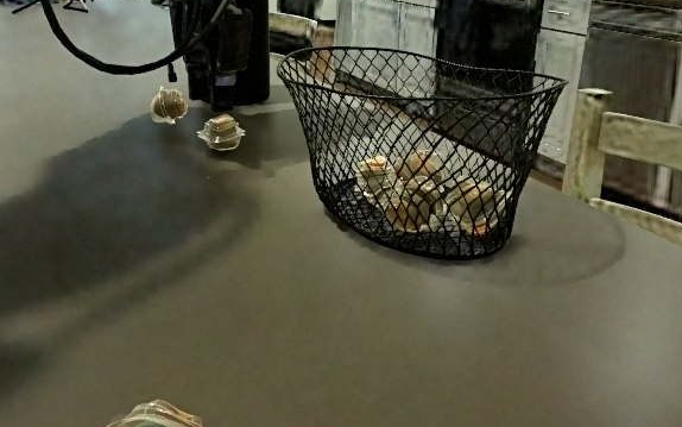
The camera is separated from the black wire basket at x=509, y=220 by forty-three centimetres.
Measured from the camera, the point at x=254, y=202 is fifty centimetres away.
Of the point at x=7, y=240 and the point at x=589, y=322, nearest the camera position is the point at x=589, y=322.
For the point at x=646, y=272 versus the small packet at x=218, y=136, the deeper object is the small packet at x=218, y=136.
